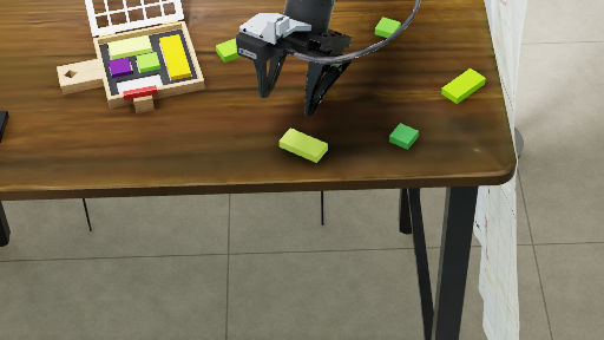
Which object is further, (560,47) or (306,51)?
(560,47)

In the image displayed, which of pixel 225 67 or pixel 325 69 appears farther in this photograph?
pixel 225 67

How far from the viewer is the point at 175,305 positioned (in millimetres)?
2267

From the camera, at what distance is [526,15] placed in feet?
9.293

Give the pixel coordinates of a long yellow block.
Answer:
(168, 45)

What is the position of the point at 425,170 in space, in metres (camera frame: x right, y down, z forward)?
(0.153, 0.001, 1.480)

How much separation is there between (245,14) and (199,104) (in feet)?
0.628

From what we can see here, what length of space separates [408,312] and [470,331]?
11.9cm

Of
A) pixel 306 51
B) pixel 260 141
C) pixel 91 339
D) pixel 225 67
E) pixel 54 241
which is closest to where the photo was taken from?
pixel 306 51

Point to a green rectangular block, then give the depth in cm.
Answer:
[467, 80], 157.4 cm

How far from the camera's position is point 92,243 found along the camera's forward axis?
237.6 centimetres

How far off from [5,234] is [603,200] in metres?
1.200

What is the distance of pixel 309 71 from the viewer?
1406 mm

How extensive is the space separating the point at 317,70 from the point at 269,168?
0.158m

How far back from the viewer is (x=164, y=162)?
4.916 ft

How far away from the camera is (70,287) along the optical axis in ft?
7.550

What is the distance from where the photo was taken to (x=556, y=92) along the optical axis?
2.649 m

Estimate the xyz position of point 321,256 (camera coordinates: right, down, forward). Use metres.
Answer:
(0.038, 0.170, 2.341)

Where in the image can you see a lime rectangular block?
[294,138]

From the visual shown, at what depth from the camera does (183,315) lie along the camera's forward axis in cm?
225.0
